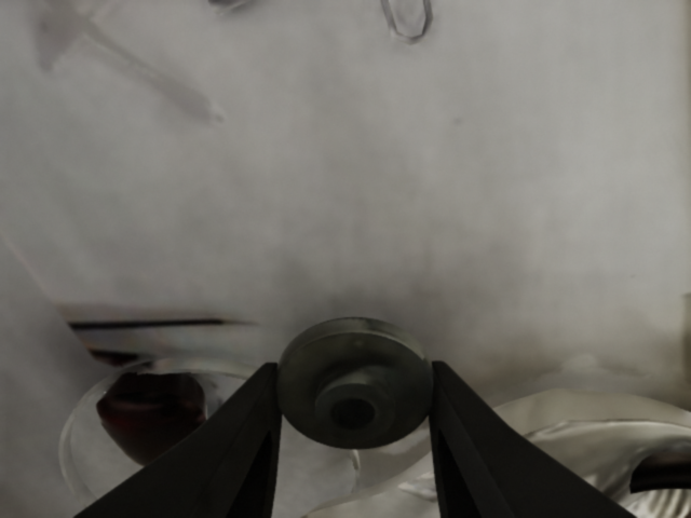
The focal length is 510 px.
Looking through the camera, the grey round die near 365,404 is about 4.5 in away.
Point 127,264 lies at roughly 5.0 in from the camera.
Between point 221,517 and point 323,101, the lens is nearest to point 221,517.
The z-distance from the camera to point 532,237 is 4.7 in.
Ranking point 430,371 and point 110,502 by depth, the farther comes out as point 430,371.
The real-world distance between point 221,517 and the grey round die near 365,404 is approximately 1.9 in.
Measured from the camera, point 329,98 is 4.1 in away.
